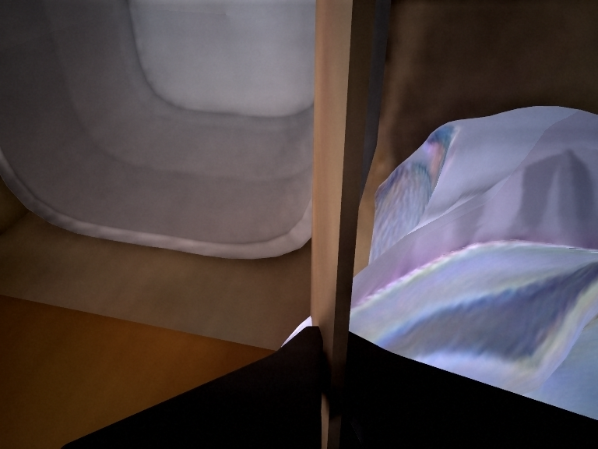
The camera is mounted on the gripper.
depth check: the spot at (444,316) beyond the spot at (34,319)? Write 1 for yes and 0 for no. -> 0
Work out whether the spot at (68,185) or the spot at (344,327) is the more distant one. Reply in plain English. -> Comparing the spot at (344,327) and the spot at (68,185), the more distant object is the spot at (68,185).
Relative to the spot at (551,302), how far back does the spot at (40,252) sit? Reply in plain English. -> The depth offset of the spot at (40,252) relative to the spot at (551,302) is 6.8 centimeters.
